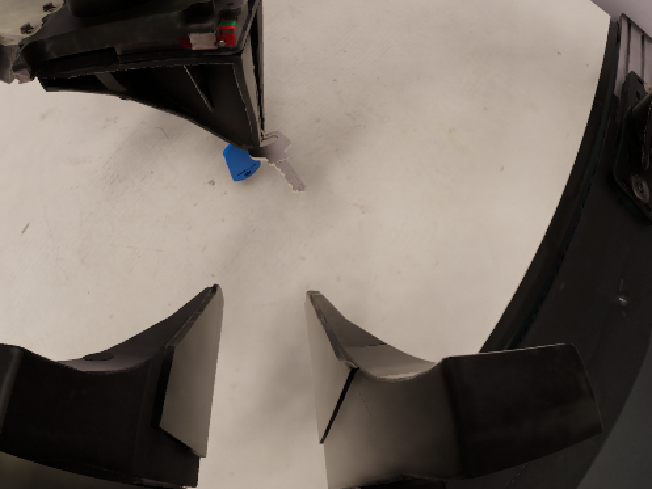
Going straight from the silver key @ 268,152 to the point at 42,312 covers 9 in.
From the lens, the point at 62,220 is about 9 in away.
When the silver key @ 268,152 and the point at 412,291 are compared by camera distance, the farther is the point at 412,291.
